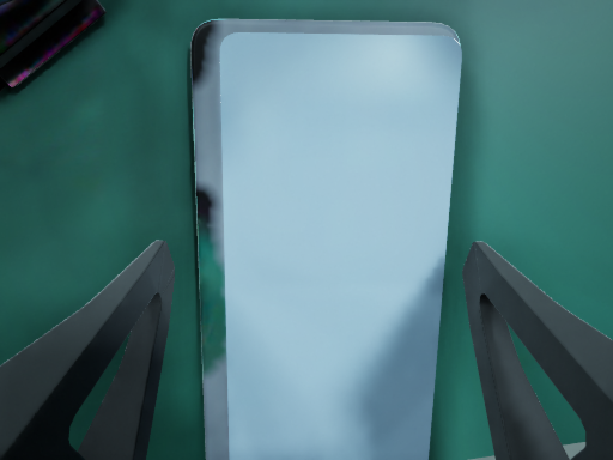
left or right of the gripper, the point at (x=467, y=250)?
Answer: right
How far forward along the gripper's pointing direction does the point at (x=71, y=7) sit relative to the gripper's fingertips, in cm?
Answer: 4cm
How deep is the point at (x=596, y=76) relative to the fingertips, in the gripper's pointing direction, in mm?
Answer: 40mm
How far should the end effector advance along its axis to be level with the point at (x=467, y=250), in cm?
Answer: 1cm
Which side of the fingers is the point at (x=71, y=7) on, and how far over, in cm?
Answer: left 7cm
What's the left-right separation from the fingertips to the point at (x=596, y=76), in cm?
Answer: right 8cm
